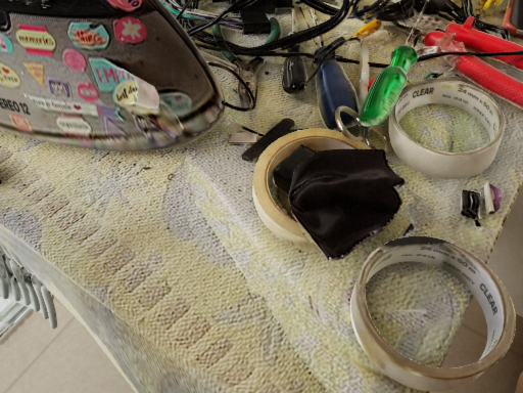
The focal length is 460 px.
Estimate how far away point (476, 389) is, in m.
1.04
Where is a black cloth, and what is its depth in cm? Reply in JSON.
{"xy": [337, 209], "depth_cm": 32.2}
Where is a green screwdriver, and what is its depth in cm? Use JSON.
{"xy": [378, 92], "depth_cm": 37.1}
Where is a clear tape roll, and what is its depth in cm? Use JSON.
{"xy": [432, 379], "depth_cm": 25.7}
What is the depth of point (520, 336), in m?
1.11
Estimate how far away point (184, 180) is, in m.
0.37
